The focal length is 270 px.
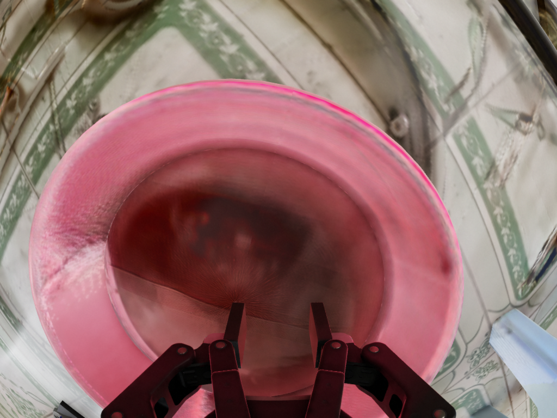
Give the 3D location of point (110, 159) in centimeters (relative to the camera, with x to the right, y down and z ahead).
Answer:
(-9.3, -2.7, 12.9)

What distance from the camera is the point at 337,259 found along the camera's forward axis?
18.2 centimetres

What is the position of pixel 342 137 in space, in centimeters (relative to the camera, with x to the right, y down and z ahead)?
(2.8, -3.1, 11.5)

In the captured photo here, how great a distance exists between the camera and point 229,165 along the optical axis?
170 mm

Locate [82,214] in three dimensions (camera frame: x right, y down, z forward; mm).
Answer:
(-128, 3, 145)

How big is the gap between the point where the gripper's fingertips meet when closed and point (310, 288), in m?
0.03

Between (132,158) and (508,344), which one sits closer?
(132,158)

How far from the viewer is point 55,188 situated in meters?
0.11

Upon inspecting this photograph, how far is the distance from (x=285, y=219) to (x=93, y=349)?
0.611 ft

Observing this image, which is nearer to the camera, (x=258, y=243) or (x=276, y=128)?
(x=276, y=128)

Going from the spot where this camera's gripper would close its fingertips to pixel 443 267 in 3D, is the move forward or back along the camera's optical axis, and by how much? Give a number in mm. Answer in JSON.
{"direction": "back", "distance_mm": 41}

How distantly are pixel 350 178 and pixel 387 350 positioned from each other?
0.10m

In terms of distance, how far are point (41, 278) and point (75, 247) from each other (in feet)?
0.11

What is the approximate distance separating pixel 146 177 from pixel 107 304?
0.12 m

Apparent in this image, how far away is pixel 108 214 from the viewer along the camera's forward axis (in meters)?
0.17

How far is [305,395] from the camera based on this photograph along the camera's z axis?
0.09m

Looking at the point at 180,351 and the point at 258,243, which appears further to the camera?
the point at 258,243

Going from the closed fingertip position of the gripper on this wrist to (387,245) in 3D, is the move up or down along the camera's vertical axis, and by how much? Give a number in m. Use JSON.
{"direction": "up", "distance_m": 0.045}

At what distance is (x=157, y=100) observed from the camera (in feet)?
0.35

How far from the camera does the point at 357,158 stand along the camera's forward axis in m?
0.12

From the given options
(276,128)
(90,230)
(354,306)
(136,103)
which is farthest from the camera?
(354,306)

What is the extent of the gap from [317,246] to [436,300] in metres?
0.09

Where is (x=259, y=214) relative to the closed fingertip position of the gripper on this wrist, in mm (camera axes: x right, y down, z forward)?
(-12, -66, 9)

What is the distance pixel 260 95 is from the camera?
0.346ft

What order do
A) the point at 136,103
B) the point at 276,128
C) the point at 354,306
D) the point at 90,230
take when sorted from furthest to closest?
the point at 354,306
the point at 90,230
the point at 276,128
the point at 136,103

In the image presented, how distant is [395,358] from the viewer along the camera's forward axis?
10.4 centimetres

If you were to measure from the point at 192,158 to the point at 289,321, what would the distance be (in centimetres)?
13.5
